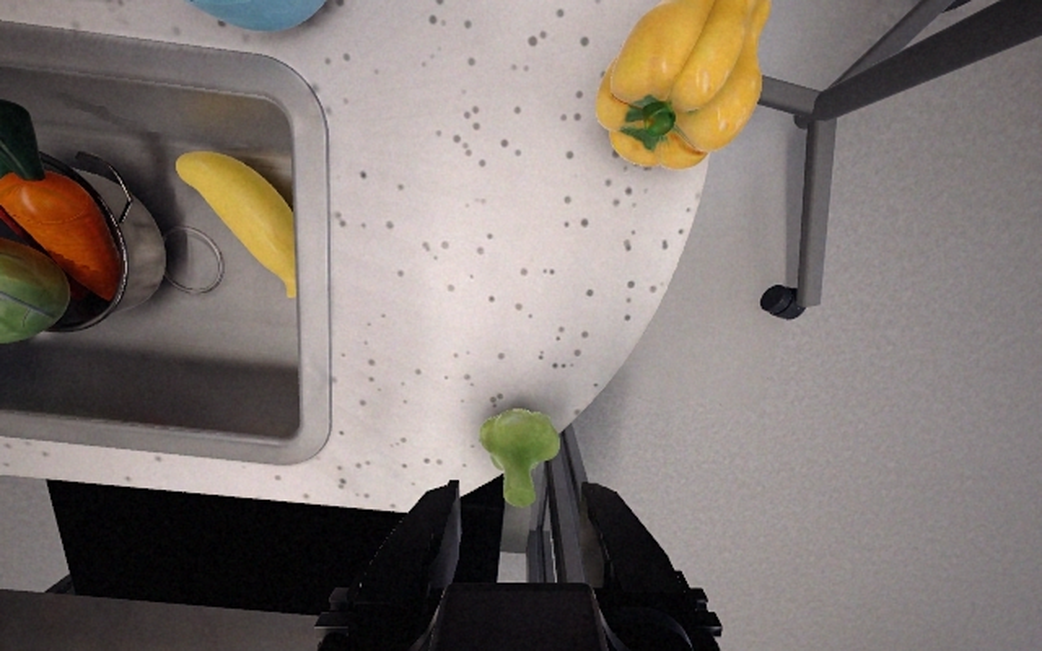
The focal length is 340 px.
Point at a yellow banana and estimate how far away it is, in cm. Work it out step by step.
Pixel: (258, 222)
Endpoints: (232, 231), (276, 191)
Span in pixels = √((276 - 232)² + (231 - 191)²) = 59 px
Real span ≈ 3.2 cm
Depth = focal length × real span / span in pixels = 340 × 3.2 / 59 = 18.4 cm
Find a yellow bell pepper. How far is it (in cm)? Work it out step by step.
Pixel: (678, 59)
Endpoints: (605, 71), (761, 89)
Span in pixels = √((761 - 605)² + (89 - 71)²) = 157 px
Real span ≈ 4.9 cm
Depth = focal length × real span / span in pixels = 340 × 4.9 / 157 = 10.6 cm
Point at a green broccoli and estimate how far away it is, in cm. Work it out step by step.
Pixel: (528, 433)
Endpoints: (496, 467), (559, 439)
Span in pixels = √((559 - 496)² + (467 - 439)²) = 69 px
Real span ≈ 3.3 cm
Depth = focal length × real span / span in pixels = 340 × 3.3 / 69 = 16.3 cm
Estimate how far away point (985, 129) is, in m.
0.65
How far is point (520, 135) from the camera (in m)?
0.15
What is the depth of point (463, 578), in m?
0.37
